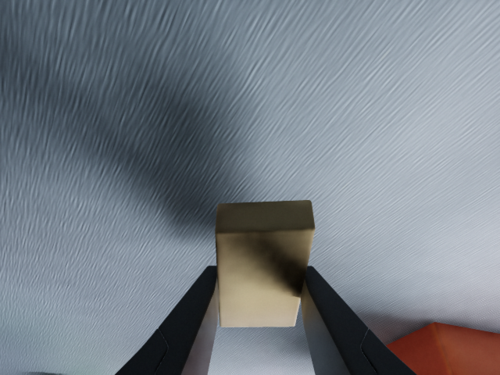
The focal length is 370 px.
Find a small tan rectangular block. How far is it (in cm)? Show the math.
Position in the image: (271, 283)
Edge pixels: (216, 264), (308, 263)
Apparent size = sqrt((308 - 216)^2 + (264 - 263)^2) = 92 px
Real size: about 2.8 cm
Distance = focal length * real size / apparent size = 370 * 2.8 / 92 = 11.3 cm
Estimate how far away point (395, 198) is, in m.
0.141
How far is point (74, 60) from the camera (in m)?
0.101
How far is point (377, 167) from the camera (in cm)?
12.9
